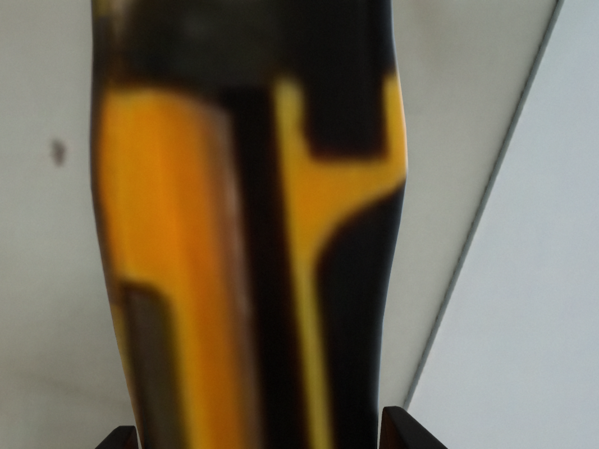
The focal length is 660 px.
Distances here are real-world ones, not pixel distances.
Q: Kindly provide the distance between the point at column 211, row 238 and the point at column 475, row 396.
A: 109 mm
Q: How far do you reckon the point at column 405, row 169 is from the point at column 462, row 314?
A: 84 mm
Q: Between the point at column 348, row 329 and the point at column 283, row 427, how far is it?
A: 17 mm
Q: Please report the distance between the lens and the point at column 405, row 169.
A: 85 mm
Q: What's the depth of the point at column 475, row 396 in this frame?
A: 165 mm
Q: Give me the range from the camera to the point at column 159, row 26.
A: 74 mm
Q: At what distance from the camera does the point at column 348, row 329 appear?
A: 87 mm
